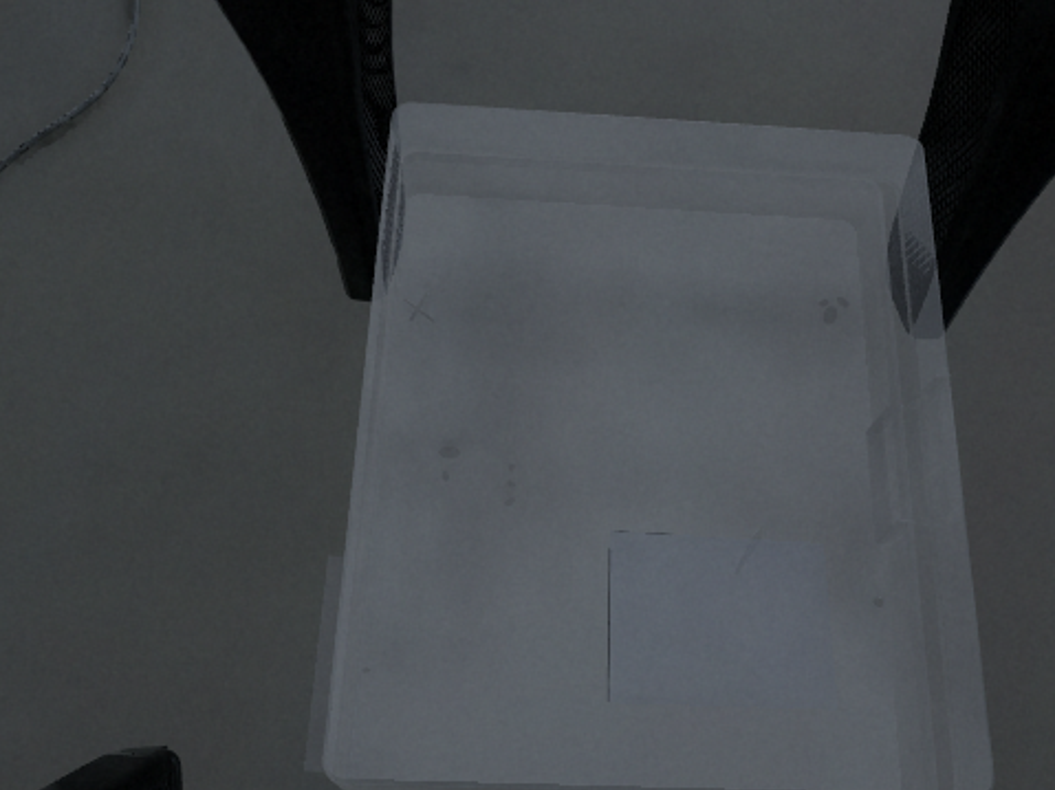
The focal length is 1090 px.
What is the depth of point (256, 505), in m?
0.262
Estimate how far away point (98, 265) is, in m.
0.282
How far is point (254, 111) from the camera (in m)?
0.304
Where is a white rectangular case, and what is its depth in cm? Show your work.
Position in the image: (538, 483)
Opposite edges: (357, 447), (962, 488)
Span in pixels = √((962 − 357)² + (488 − 447)²) = 606 px
Physical span ≈ 8.8 cm
Distance = focal length × physical span / span in pixels = 1090 × 8.8 / 606 = 15.8 cm
